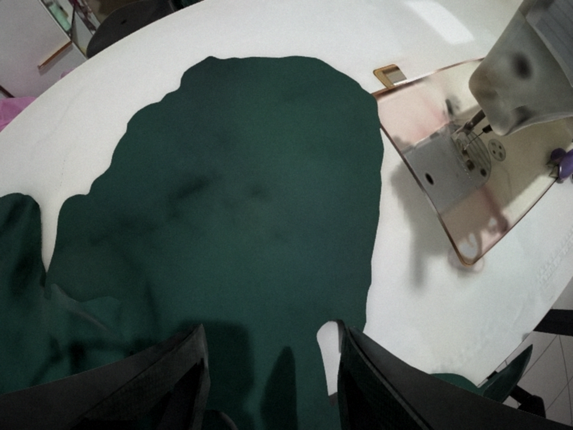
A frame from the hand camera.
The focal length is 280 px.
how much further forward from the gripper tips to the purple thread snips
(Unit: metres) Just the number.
0.160
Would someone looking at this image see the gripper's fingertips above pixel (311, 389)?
yes
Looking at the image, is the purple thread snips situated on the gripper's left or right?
right
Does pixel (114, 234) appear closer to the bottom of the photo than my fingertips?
no
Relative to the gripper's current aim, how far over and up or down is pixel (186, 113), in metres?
left 0.087, then up 0.092
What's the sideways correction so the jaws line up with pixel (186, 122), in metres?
left 0.085
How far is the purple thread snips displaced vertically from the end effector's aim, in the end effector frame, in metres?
up 0.073
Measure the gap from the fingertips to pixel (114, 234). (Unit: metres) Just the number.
0.190
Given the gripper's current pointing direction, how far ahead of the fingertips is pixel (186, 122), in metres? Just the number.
0.173
